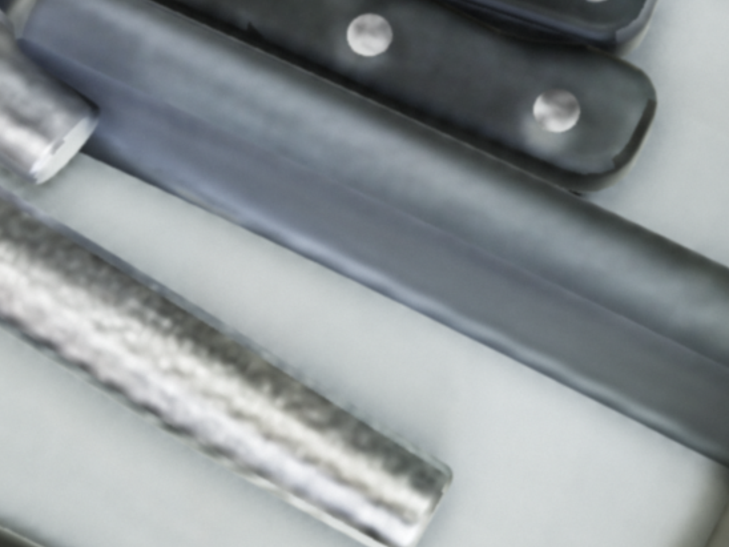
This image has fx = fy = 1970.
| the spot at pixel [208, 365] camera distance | 11.9 in |
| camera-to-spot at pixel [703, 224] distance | 13.0 in |
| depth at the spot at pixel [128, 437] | 12.8 in |
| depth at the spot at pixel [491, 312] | 12.3 in |
